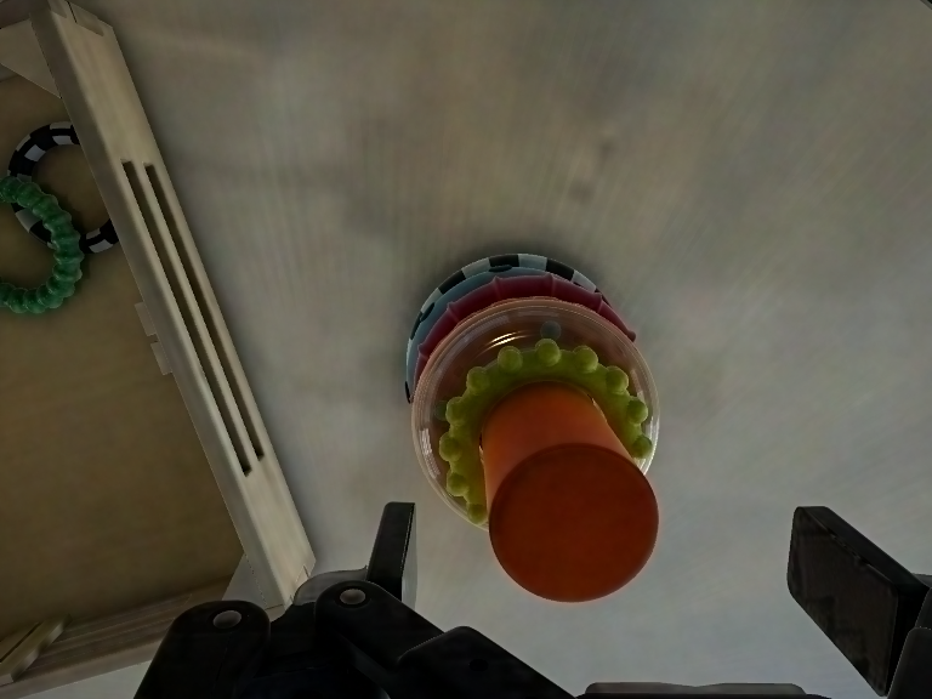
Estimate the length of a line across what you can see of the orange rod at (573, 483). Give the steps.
True size: about 3.8 cm
Endpoints: (491, 541), (624, 448)
Size in pixels = sqrt((624 - 491)^2 + (541 - 448)^2) = 162 px
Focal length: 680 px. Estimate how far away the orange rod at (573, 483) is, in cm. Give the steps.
Distance from the camera = focal length * true size / size in pixels = 680 * 3.8 / 162 = 16.0 cm
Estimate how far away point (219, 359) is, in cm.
31.9
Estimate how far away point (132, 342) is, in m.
0.337
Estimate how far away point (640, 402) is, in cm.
21.0
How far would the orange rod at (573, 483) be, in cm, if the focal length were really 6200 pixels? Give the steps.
Distance from the camera = focal length * true size / size in pixels = 6200 * 3.8 / 162 = 145.4 cm
